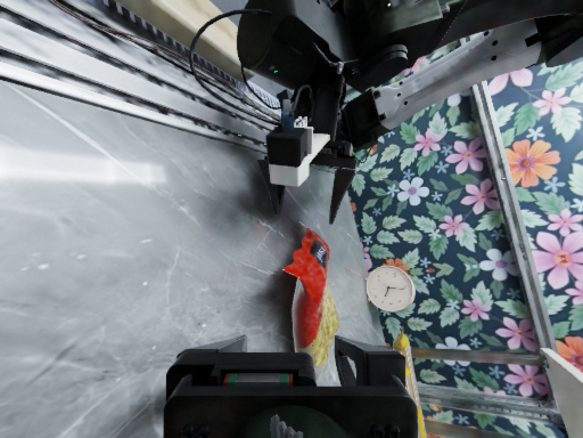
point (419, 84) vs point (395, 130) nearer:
Point (419, 84).
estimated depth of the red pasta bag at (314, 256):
288 millimetres.
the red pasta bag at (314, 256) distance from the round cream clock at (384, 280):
438 millimetres.
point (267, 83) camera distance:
429 millimetres.
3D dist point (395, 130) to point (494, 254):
457 millimetres.
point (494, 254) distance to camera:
627 millimetres.
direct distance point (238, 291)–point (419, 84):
399 millimetres.
